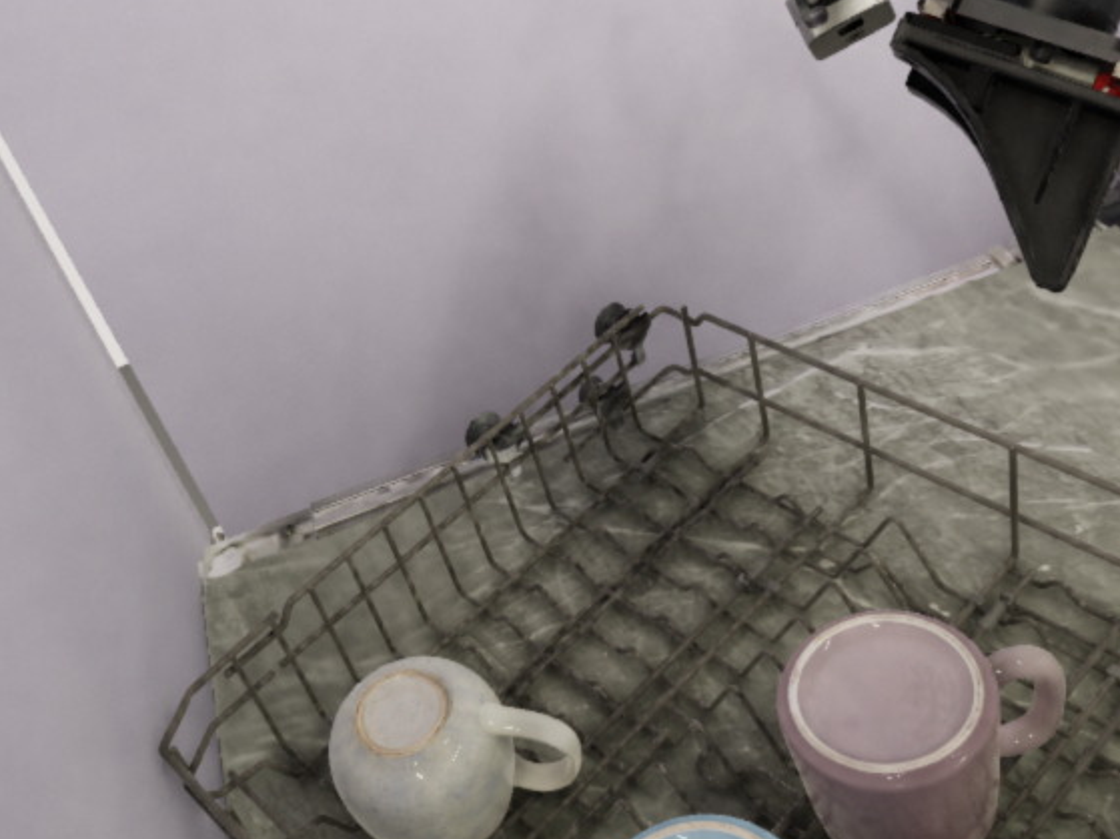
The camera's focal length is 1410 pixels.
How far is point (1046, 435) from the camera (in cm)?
89.5
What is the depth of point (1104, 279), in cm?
99.1
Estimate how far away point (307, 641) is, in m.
0.839
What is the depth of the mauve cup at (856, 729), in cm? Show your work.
Real span ≈ 10.4 cm
Edges: (777, 707), (999, 770)
Apparent span = √((999 - 777)² + (770 - 707)²) = 231 px
Depth = focal length × real span / apparent span = 1410 × 10.4 / 231 = 63.5 cm
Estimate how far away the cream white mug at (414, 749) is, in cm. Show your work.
Real span ≈ 10.3 cm
Edges: (340, 708), (508, 803)
Apparent span = √((508 - 340)² + (803 - 708)²) = 193 px
Depth = focal length × real span / apparent span = 1410 × 10.3 / 193 = 75.2 cm
